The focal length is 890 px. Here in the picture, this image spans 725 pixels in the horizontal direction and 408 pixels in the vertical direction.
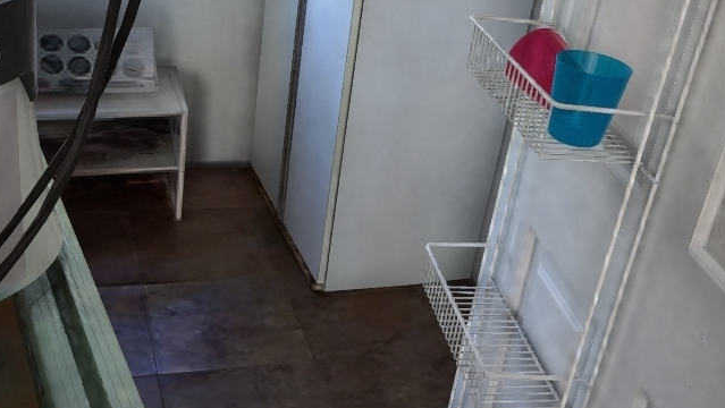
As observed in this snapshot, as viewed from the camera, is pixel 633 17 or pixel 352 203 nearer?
pixel 633 17

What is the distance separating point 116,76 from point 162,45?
0.196 meters

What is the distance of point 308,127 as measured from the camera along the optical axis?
1.971 m

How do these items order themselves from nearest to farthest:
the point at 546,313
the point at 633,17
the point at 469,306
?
1. the point at 633,17
2. the point at 546,313
3. the point at 469,306

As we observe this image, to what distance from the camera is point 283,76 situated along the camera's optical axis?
6.960 ft

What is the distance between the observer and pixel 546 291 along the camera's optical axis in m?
1.144

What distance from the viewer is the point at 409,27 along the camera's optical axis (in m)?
1.746

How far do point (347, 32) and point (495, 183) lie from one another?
1.683 ft

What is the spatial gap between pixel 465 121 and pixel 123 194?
893 mm

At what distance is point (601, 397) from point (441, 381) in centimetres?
81.1

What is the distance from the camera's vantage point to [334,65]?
1796mm

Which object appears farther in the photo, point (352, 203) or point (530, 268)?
point (352, 203)

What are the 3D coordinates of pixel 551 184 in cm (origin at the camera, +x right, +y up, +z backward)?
(23.8, 2.5, -112.8)

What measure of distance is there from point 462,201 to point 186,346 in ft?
2.243

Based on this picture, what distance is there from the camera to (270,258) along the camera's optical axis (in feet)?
6.800

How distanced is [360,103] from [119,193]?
764mm

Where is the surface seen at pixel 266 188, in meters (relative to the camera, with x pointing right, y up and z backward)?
(-0.250, 0.040, -2.314)

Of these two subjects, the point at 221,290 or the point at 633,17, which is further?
the point at 221,290

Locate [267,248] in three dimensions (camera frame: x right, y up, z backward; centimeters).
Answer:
(-22.5, -10.6, -210.9)

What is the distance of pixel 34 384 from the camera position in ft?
1.474

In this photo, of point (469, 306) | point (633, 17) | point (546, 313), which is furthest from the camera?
point (469, 306)

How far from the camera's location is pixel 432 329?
193.2cm

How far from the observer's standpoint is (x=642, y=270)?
3.004 ft
